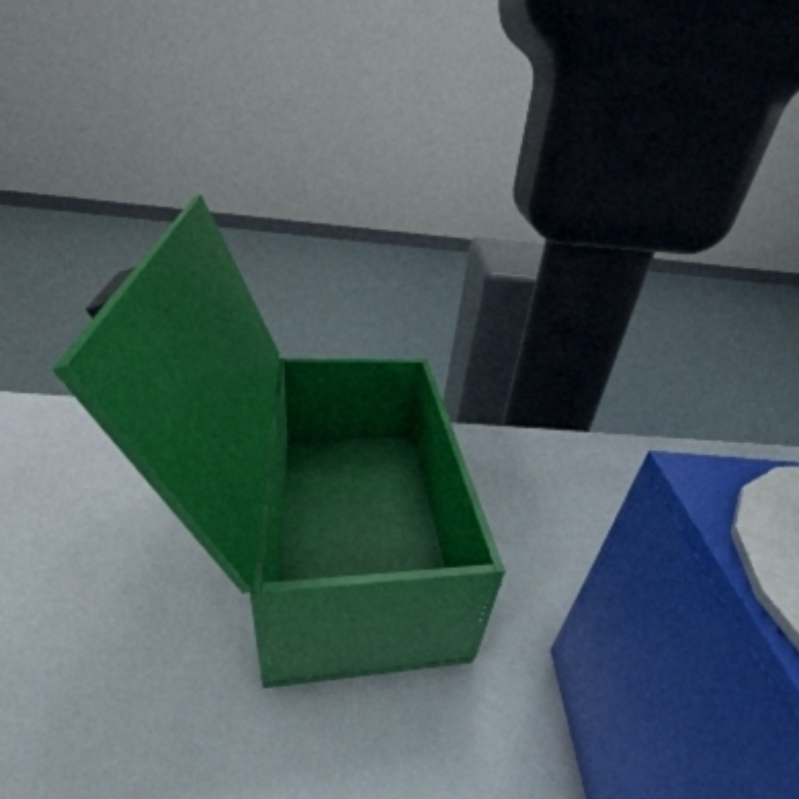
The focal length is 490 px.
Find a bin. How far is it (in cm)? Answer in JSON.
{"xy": [199, 371], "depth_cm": 18.0}
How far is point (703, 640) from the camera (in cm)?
13.2
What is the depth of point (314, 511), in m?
0.287
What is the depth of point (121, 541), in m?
0.263
